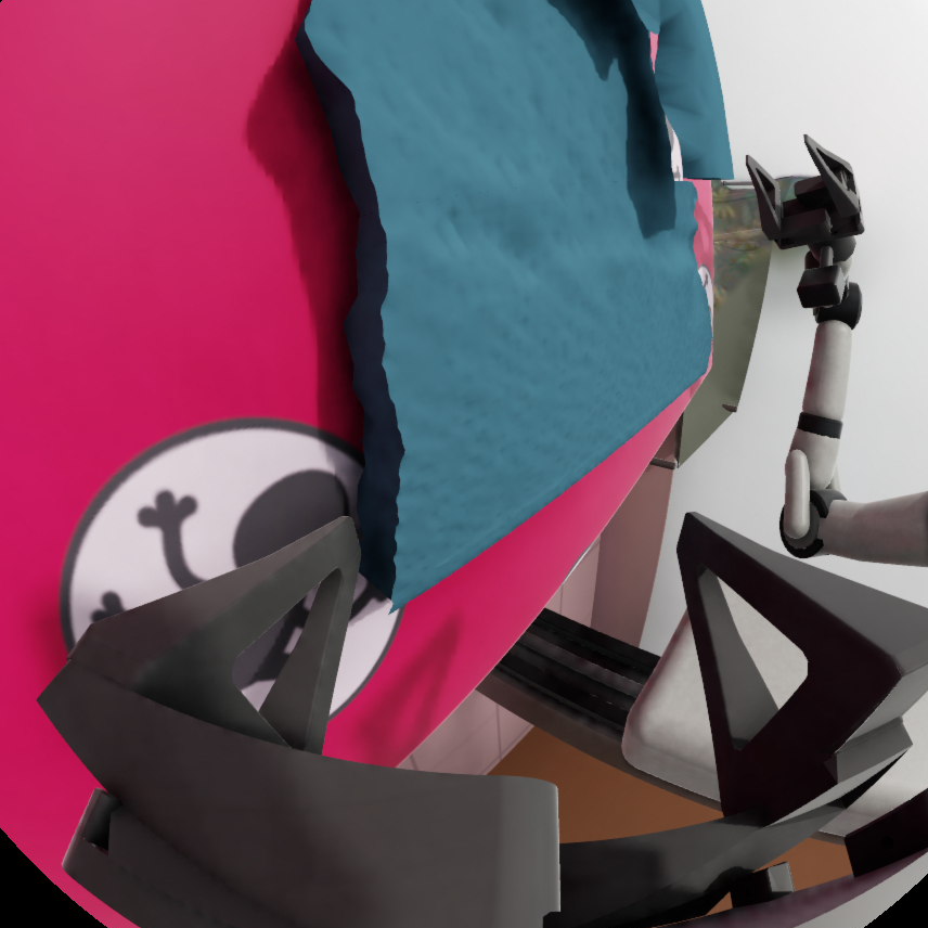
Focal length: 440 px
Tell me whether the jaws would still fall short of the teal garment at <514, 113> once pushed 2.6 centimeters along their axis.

Yes

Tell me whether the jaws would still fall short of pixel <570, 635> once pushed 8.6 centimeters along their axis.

Yes

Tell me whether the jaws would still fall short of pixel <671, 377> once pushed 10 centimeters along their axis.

Yes

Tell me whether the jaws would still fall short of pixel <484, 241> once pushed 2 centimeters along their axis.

Yes

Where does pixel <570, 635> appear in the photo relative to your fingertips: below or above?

Below

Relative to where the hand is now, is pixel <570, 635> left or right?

right

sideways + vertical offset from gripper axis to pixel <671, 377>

Right: 10.5 centimeters and down: 1.6 centimeters

